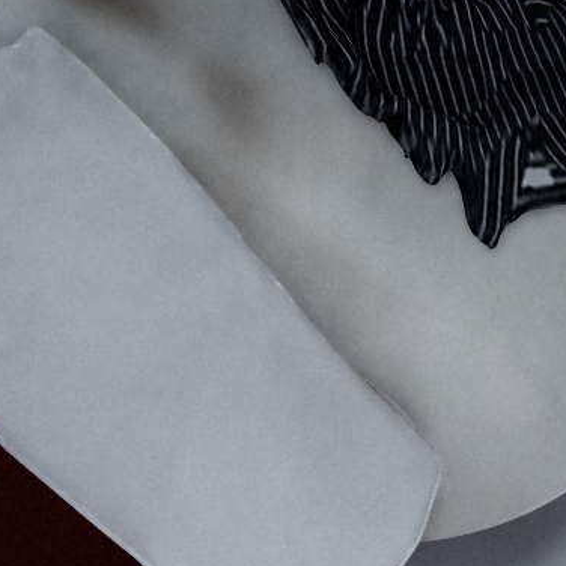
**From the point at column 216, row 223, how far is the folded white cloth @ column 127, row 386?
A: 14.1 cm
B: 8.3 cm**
A

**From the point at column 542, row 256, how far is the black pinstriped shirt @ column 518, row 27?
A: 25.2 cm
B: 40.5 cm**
A

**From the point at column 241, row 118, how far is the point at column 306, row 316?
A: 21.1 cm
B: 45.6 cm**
A

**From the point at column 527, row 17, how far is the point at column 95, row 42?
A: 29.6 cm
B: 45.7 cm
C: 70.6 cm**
B

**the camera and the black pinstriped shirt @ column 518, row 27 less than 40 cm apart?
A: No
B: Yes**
A

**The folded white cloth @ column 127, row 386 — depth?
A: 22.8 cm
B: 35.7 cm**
B

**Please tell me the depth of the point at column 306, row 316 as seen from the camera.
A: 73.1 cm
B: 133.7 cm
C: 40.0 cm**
C

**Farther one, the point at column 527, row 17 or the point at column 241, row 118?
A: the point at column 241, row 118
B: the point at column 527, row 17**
B

